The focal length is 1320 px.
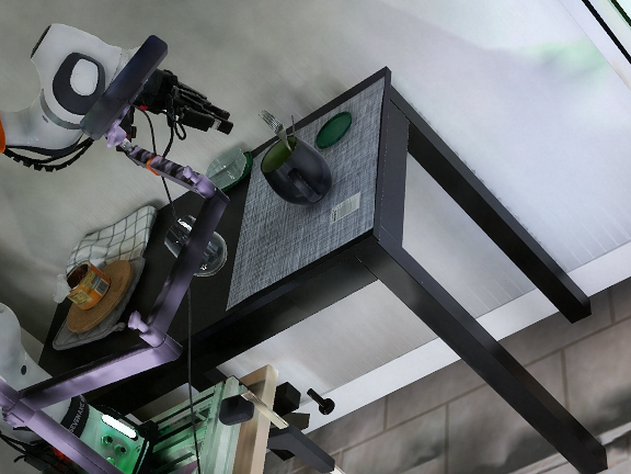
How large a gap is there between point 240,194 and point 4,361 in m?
0.776

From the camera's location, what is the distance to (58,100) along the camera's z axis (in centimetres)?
210.6

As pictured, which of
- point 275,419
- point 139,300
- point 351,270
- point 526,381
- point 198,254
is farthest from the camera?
point 139,300

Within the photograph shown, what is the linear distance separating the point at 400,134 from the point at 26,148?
0.707 meters

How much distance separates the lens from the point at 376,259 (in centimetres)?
222.8

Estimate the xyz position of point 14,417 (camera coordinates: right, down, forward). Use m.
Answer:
(-0.397, 0.238, 1.739)

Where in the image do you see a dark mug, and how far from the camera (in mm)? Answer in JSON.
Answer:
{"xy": [301, 180], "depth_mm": 2291}

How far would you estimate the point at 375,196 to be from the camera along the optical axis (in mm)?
2253

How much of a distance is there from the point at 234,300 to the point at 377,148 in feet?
1.215

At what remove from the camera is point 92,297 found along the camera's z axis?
8.768 feet

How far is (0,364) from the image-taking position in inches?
77.19

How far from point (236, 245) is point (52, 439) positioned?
78.3 centimetres

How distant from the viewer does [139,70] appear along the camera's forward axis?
182.3 centimetres

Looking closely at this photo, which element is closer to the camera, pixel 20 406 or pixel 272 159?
pixel 20 406

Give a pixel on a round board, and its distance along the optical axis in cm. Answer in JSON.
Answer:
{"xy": [118, 279], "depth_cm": 269.1}

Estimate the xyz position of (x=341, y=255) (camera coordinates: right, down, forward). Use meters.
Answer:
(0.043, 0.030, 2.213)

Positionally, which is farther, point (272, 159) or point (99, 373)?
point (272, 159)

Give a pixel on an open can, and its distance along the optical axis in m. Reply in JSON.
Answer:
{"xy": [85, 289], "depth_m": 2.661}

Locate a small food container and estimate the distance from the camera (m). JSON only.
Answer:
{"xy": [230, 168], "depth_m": 2.627}

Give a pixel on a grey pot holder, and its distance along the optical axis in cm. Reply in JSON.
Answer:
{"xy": [110, 325], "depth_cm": 260.1}

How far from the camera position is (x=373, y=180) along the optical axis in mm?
2292

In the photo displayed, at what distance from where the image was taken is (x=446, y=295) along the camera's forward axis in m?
2.320
